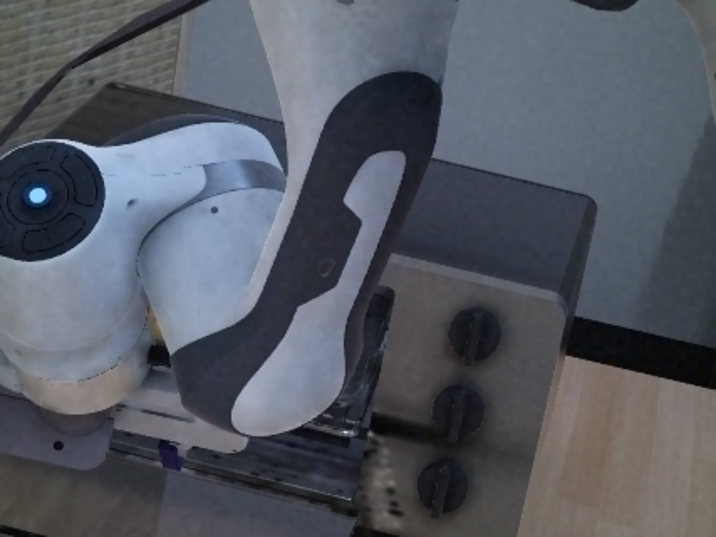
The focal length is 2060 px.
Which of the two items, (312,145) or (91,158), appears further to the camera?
(91,158)

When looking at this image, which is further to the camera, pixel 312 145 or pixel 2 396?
pixel 2 396

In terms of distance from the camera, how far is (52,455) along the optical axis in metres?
1.234

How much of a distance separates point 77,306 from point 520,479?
18.43 inches

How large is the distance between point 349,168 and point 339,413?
57.9cm

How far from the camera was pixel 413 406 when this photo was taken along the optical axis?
145.0cm

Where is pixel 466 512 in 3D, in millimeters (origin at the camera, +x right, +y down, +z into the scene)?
(77, 173, 1463)

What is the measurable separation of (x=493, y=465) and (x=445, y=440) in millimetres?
38

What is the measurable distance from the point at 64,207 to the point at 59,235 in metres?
0.019

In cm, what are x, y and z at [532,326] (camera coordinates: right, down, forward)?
(12.0, 4.0, 141.8)

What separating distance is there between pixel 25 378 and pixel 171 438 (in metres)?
0.124

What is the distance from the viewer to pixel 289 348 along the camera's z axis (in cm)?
104.8

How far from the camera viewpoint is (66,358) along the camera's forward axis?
3.724 feet

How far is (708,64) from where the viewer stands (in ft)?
2.656

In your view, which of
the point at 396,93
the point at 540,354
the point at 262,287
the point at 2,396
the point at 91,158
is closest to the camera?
the point at 396,93

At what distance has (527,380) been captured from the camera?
4.687 ft

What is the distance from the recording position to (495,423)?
1.441m

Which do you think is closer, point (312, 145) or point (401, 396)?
point (312, 145)

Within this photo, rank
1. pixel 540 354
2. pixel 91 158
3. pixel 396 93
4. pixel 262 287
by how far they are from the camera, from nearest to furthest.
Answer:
pixel 396 93 → pixel 262 287 → pixel 91 158 → pixel 540 354

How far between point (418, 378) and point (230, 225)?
0.388m

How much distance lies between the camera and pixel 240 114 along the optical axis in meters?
1.657

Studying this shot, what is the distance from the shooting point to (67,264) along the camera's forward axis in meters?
1.052

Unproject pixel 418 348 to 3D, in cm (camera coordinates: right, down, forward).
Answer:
(4.2, 5.6, 143.7)
